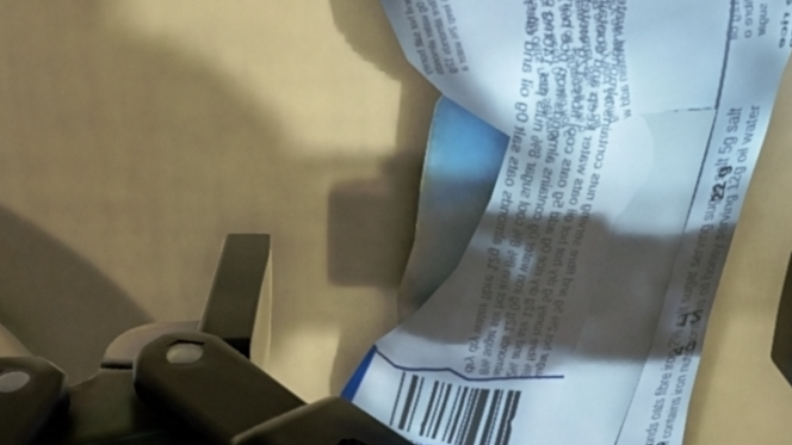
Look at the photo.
> Would you need to slide right to line up with point (x=333, y=307)?
No.
> Is point (x=742, y=436) leftwards compared to the claw?
No.
> Looking at the wrist feed, should the fingers be moved up or down to point at point (x=742, y=436)?
It's down.
> fingertips to point (x=742, y=436), forward component along the approach axis only?
0.4 inches forward.
